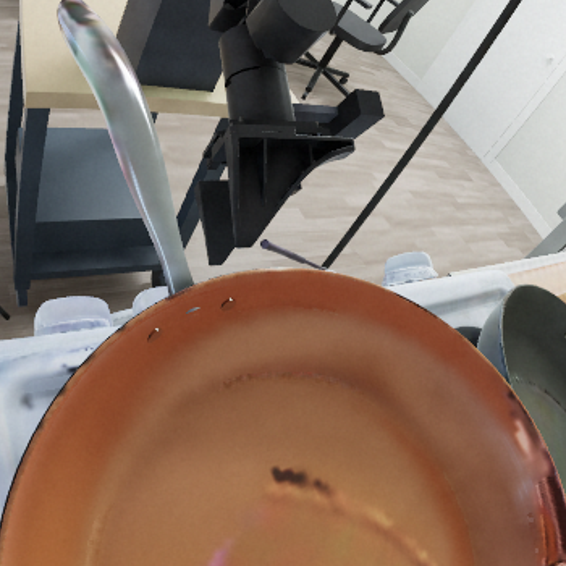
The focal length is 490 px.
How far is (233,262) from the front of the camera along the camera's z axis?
1609mm

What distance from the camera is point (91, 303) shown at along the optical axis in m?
0.299

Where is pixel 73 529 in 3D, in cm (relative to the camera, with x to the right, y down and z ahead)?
(-7.8, 9.6, 15.8)

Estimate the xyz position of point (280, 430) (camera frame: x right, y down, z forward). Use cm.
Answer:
(0.0, 7.5, 23.9)

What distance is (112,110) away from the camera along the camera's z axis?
7.97 inches

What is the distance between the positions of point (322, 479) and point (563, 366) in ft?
1.008

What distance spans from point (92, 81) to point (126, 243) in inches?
42.03

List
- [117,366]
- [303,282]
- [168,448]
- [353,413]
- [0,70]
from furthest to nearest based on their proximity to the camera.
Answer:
[0,70]
[353,413]
[303,282]
[168,448]
[117,366]

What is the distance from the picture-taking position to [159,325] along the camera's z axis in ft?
0.648

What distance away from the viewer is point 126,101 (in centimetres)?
20.6

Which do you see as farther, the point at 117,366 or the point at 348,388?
the point at 348,388

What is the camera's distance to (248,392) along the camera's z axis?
0.796 ft

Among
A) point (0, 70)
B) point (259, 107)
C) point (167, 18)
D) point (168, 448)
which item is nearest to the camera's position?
point (168, 448)

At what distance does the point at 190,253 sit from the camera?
1545 millimetres

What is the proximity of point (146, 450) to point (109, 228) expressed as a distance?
3.401ft

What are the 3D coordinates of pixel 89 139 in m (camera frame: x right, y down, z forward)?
(-0.535, -0.403, 1.242)

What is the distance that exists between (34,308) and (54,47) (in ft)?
2.478

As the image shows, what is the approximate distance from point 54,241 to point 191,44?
0.673 meters

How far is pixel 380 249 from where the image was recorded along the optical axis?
205.6 cm

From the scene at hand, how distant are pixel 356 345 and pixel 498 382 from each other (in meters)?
0.092

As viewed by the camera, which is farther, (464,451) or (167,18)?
(167,18)

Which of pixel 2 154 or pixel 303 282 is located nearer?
pixel 303 282

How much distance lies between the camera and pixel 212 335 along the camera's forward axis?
228mm
